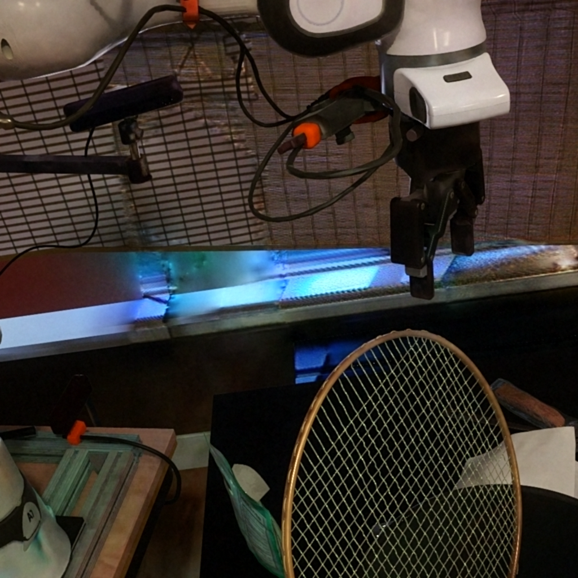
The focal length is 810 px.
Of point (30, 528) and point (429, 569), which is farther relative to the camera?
point (30, 528)

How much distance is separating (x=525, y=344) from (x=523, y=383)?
1.822ft

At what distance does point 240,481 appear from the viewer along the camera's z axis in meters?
0.929

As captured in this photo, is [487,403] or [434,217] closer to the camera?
[434,217]

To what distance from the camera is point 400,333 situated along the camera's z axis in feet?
2.188

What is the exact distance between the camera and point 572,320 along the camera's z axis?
182.4 cm

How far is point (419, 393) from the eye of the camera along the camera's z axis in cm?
127.8

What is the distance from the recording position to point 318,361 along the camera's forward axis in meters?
1.848

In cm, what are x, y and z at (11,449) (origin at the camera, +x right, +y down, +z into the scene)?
(-44.6, 25.8, 129.1)

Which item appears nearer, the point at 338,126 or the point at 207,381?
the point at 338,126

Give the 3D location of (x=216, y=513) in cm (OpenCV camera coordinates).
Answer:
(-10.3, 32.0, 114.8)

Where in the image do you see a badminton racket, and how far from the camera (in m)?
(513,472), 0.758 m

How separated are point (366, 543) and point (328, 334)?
38.14 inches

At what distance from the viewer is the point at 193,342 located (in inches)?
79.28

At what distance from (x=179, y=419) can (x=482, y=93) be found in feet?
5.578

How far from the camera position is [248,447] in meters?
1.243

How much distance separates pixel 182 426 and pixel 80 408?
0.911 m

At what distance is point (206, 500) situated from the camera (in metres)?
1.170

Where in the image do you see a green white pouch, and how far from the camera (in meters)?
(263, 535), 0.984 meters
